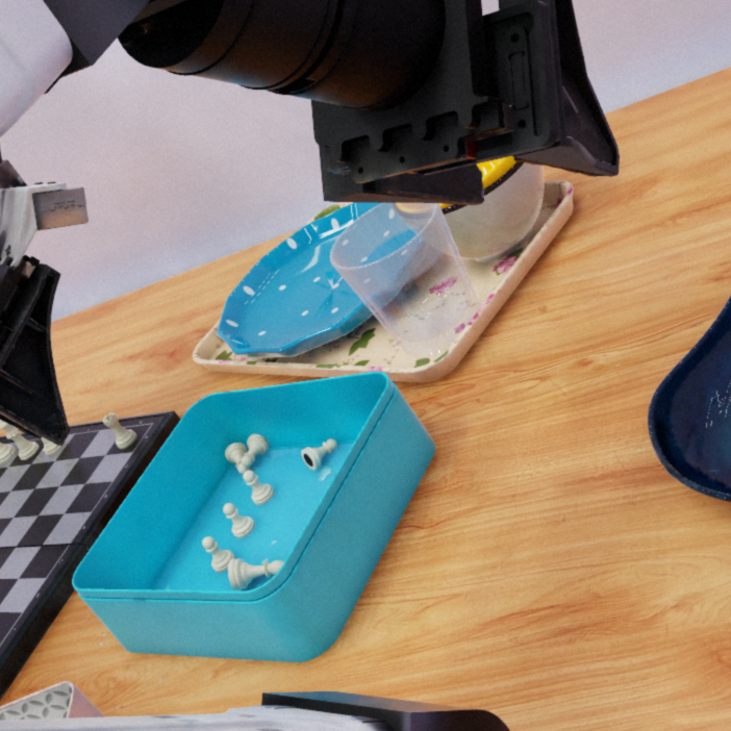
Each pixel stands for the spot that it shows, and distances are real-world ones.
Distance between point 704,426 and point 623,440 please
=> 5.4 centimetres
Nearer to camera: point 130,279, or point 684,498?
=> point 684,498
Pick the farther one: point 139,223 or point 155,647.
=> point 139,223
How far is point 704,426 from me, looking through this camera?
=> 67.9 centimetres
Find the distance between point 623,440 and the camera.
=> 71.8 centimetres
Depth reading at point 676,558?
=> 62.7 centimetres
